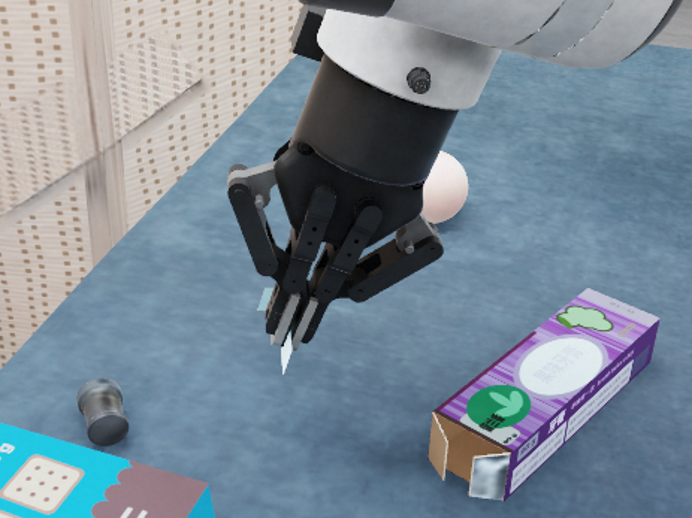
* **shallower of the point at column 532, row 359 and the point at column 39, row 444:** the point at column 39, row 444
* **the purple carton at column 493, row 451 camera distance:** 67.9 cm
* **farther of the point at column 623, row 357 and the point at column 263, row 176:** the point at column 623, row 357
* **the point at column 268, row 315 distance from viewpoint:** 61.6 cm
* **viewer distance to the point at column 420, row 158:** 54.7 cm
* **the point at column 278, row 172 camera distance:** 56.7 cm
